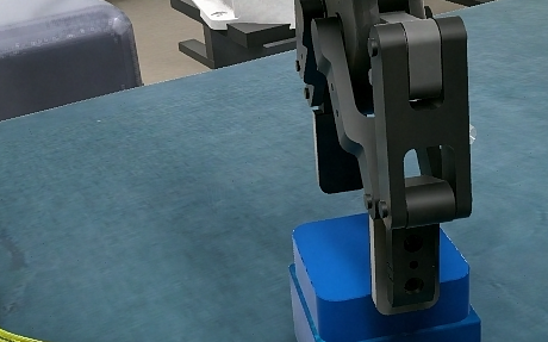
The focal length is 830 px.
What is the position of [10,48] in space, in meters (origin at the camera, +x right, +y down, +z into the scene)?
(-0.247, -0.115, 0.786)

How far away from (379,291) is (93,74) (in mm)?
610

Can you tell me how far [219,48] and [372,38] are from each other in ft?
2.180

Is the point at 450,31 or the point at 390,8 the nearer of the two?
the point at 450,31

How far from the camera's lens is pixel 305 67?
1.044 ft

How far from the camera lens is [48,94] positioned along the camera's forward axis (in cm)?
81.6

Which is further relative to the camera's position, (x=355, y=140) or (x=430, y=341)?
(x=430, y=341)

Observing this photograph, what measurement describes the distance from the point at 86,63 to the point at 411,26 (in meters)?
0.644

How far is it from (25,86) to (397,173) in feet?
2.092

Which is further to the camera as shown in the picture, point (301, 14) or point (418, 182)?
point (301, 14)

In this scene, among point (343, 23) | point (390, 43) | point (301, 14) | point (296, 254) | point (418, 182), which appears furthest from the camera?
point (296, 254)

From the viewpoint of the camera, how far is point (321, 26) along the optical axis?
0.268m

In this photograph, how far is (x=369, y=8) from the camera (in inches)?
9.67

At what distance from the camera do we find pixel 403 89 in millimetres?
225

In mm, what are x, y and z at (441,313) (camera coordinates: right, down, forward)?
(62, 53, 307)

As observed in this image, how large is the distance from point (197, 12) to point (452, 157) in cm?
66.3

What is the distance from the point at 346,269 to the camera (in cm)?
31.4

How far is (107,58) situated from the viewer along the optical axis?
0.833 m

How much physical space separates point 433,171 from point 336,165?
10.3cm

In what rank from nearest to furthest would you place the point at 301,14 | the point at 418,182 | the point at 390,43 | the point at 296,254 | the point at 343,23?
the point at 390,43 < the point at 418,182 < the point at 343,23 < the point at 301,14 < the point at 296,254

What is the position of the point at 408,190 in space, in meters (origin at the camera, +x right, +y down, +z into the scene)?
(0.039, 0.005, 0.239)

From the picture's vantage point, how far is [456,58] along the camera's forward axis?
0.224 m

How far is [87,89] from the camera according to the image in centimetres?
83.4
